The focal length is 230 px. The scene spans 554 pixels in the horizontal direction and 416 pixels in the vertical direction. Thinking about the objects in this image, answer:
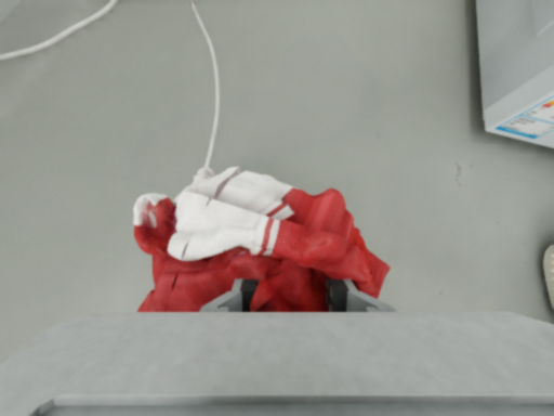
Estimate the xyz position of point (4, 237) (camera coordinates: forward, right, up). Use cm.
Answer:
(28.9, -34.1, -3.7)

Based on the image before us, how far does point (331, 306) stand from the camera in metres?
0.135

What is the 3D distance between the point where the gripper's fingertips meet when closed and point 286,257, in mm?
25

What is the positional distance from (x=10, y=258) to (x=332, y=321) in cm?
39.9

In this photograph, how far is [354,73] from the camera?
41.8 centimetres

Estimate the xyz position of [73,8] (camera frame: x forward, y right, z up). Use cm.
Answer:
(39.8, -35.2, 34.5)

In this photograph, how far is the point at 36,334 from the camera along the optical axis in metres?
0.264

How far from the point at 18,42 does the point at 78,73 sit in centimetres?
11.2

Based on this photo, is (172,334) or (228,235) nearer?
(172,334)

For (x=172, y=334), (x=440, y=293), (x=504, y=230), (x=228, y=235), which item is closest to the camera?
(x=172, y=334)

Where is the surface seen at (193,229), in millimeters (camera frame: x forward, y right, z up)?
(159, -58, -15)

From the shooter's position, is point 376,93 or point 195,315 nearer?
point 195,315

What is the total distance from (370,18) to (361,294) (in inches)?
22.01

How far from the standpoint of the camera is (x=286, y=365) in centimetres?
7.2

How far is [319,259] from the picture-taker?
0.450 feet

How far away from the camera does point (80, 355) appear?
0.247 ft

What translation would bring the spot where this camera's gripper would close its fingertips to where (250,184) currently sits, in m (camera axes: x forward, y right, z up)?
(0.026, -0.030, 0.070)

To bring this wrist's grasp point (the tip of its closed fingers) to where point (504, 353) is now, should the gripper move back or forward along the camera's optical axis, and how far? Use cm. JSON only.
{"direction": "back", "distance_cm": 7.5}

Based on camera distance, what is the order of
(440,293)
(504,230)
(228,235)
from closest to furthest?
(228,235) < (440,293) < (504,230)

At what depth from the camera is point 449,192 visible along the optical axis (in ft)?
1.209

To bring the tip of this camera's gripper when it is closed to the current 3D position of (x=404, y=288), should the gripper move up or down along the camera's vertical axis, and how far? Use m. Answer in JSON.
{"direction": "down", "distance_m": 0.059}

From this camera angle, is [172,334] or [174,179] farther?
[174,179]

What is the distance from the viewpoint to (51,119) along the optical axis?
0.338 m

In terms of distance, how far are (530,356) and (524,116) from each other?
1.350 feet

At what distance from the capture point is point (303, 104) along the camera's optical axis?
1.274 ft

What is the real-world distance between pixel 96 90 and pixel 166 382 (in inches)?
17.67

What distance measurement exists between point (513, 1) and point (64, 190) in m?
0.744
